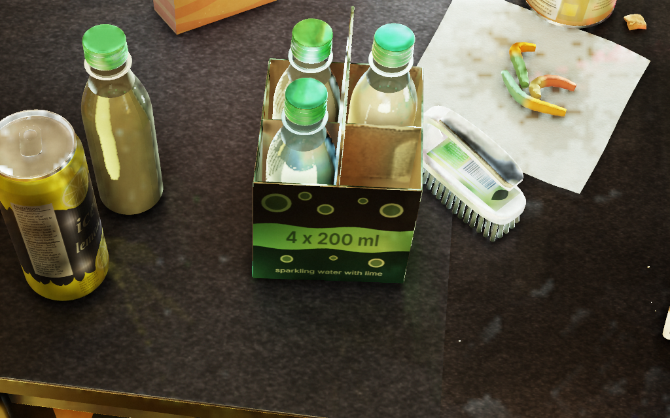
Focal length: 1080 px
Can you see whether the spot at column 2, row 383 or the gummy worm at column 554, row 81 is farther from the camera?
Answer: The gummy worm at column 554, row 81
what is distance between the bottle at column 386, row 40 and the gummy worm at column 554, row 81
Answer: 245mm
Checking: how far is the spot at column 654, row 346 from my camera right now?
Answer: 771mm
How much distance separates the camera from the spot at column 141, row 232?
Answer: 805mm
For this image, determine the depth of the bottle at column 386, row 40.
Answer: 699mm
